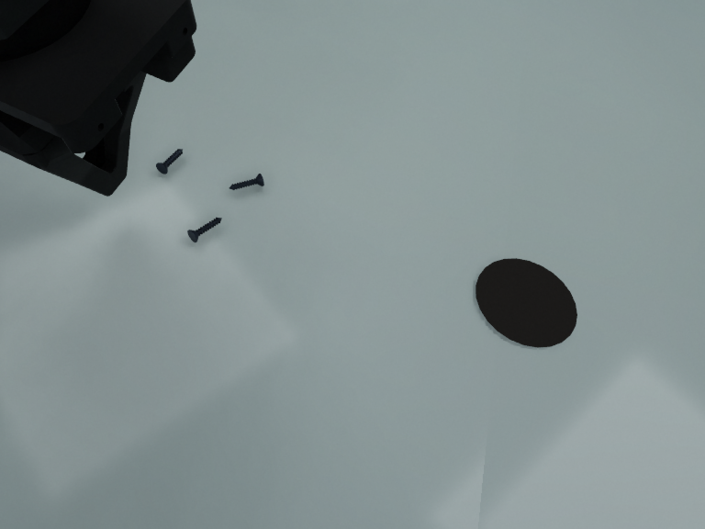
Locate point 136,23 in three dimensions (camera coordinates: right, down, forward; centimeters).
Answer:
(-6.7, -7.4, 16.9)

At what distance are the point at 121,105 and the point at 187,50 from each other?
47 millimetres

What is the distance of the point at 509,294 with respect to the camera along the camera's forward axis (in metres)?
0.28

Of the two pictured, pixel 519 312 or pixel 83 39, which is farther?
pixel 519 312

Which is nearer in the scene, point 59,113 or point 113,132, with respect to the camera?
point 59,113

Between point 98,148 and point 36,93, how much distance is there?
0.317 feet

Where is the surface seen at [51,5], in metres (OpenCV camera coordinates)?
(-0.086, -0.074, 0.156)

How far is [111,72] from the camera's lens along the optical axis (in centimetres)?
16.0

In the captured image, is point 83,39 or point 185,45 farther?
point 185,45

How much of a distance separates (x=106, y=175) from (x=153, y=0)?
0.10m

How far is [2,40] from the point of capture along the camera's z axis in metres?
0.15

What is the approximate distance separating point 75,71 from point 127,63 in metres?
0.01

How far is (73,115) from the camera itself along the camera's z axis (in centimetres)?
15.2

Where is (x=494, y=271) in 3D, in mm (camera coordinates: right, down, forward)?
(75, 4, 291)

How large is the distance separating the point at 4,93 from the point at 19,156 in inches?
1.23

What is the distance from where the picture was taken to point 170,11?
17.2 cm

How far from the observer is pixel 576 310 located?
28.3 cm

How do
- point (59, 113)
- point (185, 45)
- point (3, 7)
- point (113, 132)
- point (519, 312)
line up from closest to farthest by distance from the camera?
1. point (3, 7)
2. point (59, 113)
3. point (185, 45)
4. point (113, 132)
5. point (519, 312)

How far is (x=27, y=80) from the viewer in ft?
0.51

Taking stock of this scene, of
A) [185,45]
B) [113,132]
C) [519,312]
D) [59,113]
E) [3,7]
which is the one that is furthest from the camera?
[519,312]

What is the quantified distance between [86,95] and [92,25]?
28mm

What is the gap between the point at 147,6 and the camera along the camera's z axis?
0.17m

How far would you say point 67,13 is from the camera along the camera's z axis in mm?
162
